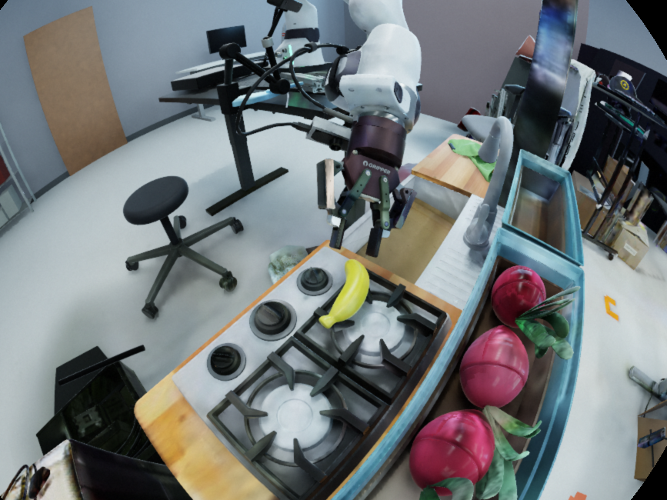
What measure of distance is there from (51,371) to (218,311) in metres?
0.947

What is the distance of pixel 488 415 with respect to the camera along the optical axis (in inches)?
5.10

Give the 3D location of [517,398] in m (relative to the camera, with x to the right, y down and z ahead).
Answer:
(0.141, 0.111, 0.155)

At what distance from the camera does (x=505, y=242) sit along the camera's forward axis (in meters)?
0.224

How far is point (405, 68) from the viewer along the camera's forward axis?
0.303 metres

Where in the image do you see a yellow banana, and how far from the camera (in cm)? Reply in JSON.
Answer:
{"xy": [351, 296], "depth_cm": 29.8}

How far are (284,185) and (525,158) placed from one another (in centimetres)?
147.5

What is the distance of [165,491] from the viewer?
1.122ft

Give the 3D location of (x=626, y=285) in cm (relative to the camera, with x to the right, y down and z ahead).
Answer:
(186.7, 20.9, 102.4)

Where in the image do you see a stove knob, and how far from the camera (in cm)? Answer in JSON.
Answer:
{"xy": [271, 312], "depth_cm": 31.5}

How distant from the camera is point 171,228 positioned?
3.439 feet

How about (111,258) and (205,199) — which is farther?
(205,199)

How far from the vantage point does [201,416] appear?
236 millimetres

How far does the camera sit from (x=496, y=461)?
9.8cm

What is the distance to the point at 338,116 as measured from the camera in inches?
12.52

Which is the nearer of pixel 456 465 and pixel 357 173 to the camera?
pixel 456 465

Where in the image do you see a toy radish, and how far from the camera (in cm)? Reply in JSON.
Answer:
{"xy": [451, 465], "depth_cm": 9.8}

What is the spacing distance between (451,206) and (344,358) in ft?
1.622

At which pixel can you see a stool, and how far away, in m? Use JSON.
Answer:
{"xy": [157, 200], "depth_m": 0.872}

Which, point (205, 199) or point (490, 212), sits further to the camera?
point (205, 199)

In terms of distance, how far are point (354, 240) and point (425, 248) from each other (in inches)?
6.95
